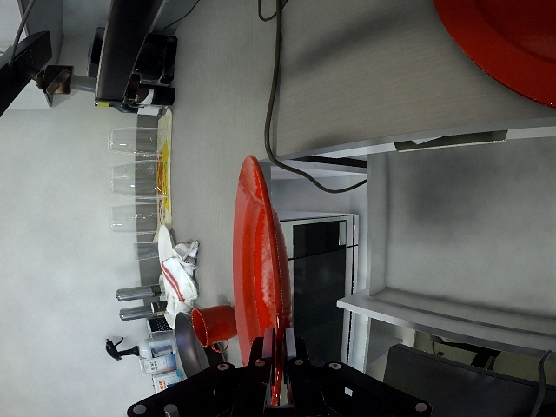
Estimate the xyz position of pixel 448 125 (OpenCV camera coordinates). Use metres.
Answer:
(0.166, -0.081, 0.233)

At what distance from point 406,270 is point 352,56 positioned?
20.69 inches

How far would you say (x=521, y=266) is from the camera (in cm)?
41.3

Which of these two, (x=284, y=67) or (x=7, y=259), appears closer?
(x=284, y=67)

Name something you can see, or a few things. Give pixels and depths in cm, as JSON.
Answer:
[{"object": "red plate", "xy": [250, 272], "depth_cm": 36.8}, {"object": "dark wine bottle", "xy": [165, 97], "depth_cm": 90.0}, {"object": "white towel", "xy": [184, 274], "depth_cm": 75.3}]

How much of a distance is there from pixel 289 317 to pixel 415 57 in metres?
0.285

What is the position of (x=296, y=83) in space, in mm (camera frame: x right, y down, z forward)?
(29, -192, 407)

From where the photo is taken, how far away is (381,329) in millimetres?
1166

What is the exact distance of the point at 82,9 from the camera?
2.287 ft

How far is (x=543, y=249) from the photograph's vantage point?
37.5cm

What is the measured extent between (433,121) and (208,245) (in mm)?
588

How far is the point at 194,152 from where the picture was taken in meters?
0.757

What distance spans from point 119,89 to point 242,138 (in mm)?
358

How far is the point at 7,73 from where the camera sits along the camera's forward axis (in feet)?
0.425

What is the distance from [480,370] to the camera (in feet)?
0.969

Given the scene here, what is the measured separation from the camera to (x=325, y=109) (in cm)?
36.4

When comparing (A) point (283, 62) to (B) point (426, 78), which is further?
(A) point (283, 62)

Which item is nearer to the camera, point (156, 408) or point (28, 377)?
point (156, 408)
